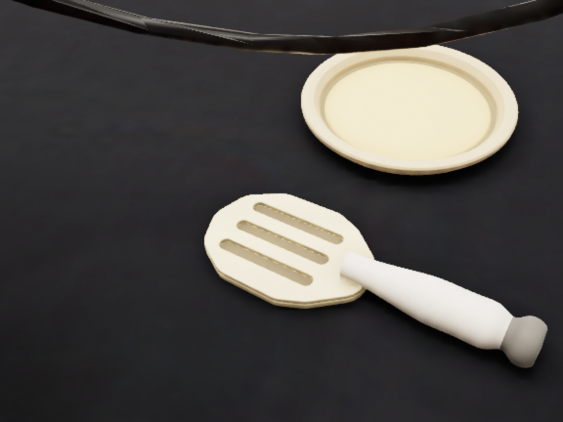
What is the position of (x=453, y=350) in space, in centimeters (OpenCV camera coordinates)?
(7.5, 6.1, 28.8)

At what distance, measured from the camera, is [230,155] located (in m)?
0.39

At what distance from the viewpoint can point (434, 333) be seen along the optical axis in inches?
11.59

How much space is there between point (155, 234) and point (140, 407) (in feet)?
0.32

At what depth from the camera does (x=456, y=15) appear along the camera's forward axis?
0.49 metres

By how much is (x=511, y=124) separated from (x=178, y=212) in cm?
19.5

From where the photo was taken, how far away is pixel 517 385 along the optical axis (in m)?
0.27

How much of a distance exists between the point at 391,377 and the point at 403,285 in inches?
1.57

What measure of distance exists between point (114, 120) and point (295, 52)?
0.18 metres

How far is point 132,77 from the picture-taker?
0.45 metres

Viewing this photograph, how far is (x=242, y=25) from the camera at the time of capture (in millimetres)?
490

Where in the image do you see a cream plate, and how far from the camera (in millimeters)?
[444,124], 390 millimeters

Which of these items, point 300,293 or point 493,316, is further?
point 300,293

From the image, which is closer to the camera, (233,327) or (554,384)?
(554,384)

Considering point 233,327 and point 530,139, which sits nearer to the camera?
point 233,327

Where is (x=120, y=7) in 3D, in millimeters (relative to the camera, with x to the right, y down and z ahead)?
(-124, -157, 515)

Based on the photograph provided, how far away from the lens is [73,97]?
433 millimetres

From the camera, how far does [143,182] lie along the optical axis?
37.3 cm
